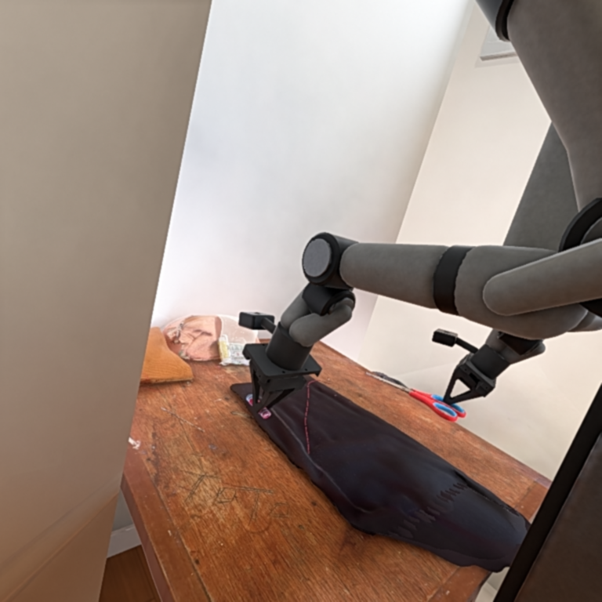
depth reading for the surface at (252, 400): 53.1 cm
farther one between the dark garment at (360, 477) and the surface at (542, 524): the dark garment at (360, 477)
nearer the camera, the surface at (267, 324) or the surface at (551, 301): the surface at (551, 301)
the surface at (423, 283) depth from viewpoint: 32.1 cm
Euclidean the dark garment at (360, 477)–the surface at (423, 283): 32.1 cm
the surface at (567, 269) camera range: 21.8 cm
camera-to-surface at (599, 171) distance: 21.9 cm
